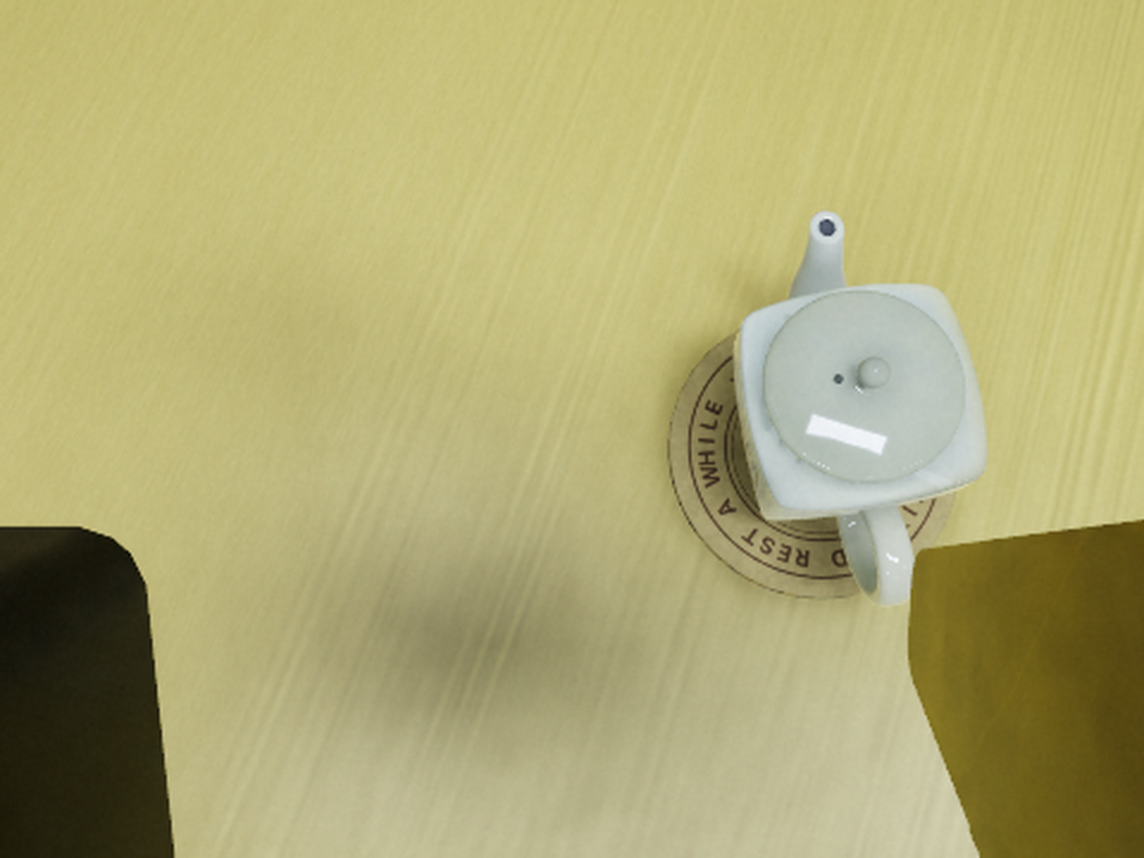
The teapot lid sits 250mm from the camera.
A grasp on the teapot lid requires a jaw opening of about 52mm.
